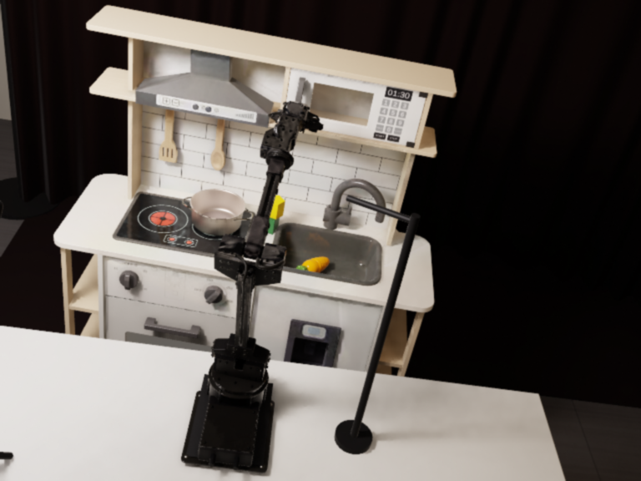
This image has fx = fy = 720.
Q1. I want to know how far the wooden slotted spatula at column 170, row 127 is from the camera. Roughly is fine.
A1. 159 centimetres.

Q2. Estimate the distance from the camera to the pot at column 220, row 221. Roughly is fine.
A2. 155 centimetres.

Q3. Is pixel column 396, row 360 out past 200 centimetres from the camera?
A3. No.

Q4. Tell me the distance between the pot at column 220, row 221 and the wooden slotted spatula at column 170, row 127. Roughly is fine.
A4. 24 centimetres.

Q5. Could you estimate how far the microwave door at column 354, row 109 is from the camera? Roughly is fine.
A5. 146 centimetres.

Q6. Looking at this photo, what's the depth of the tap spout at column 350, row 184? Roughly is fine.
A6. 160 centimetres.

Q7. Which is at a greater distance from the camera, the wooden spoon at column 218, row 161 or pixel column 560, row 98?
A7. Pixel column 560, row 98.

